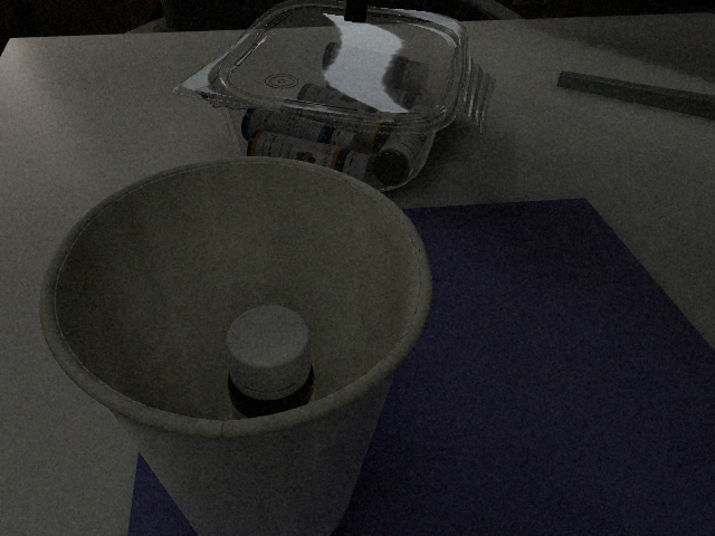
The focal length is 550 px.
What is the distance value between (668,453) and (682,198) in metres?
0.209

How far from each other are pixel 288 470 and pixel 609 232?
0.273 metres

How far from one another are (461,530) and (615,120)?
14.74 inches

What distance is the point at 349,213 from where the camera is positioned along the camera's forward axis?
0.159 meters

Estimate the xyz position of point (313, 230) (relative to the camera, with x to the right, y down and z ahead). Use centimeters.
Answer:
(-1.4, -1.2, 16.9)

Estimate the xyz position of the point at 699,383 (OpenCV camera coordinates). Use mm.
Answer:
(153, 52, 246)

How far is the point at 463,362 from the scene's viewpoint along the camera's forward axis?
247 millimetres

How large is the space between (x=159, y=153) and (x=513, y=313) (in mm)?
253

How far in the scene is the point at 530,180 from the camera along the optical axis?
0.370m

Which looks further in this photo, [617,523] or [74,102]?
[74,102]

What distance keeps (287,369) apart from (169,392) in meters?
0.065

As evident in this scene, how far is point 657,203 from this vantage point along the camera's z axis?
357mm

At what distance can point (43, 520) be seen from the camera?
0.188 meters

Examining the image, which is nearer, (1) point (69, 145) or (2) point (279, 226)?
(2) point (279, 226)

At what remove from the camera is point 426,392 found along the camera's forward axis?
23.4 cm

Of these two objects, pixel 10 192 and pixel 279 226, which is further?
pixel 10 192

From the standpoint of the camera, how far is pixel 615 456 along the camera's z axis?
0.216 m

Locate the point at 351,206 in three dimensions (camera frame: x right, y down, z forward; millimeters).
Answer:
(-2, -18, 157)

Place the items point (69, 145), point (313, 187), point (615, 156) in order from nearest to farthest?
point (313, 187), point (69, 145), point (615, 156)

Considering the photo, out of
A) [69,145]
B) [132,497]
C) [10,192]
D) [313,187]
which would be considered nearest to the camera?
[313,187]

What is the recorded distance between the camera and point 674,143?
1.383 feet

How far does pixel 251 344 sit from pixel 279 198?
5.0 centimetres

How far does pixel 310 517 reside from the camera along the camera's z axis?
0.501 ft
